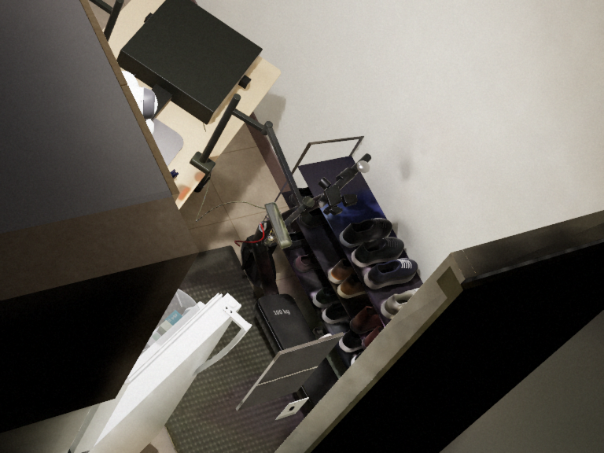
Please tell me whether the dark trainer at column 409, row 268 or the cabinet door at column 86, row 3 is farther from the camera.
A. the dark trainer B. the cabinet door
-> A.
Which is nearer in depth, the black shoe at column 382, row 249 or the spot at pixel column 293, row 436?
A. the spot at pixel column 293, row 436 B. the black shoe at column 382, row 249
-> A.
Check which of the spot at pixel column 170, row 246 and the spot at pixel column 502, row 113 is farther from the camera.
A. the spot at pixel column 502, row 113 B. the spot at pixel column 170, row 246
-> A.
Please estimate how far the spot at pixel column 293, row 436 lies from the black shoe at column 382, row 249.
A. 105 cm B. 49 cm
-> A.
